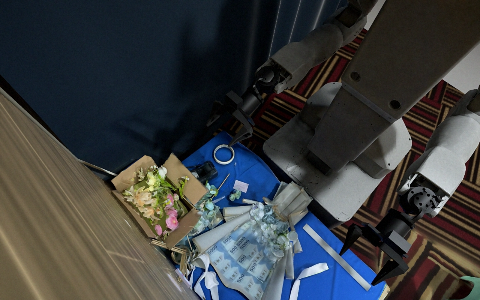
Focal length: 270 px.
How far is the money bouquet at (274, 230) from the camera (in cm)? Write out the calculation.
Actual size ≈ 45.5 cm
Edges: (222, 282), (310, 196)
Size in the image = √((310 − 222)² + (282 − 196)²) = 123 px
Distance from the camera = focal length × actual size ÷ size in the image = 270 × 45.5 ÷ 123 = 99.9 cm
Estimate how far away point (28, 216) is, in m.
0.225
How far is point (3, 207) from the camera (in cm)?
20.0
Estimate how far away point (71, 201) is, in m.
0.382
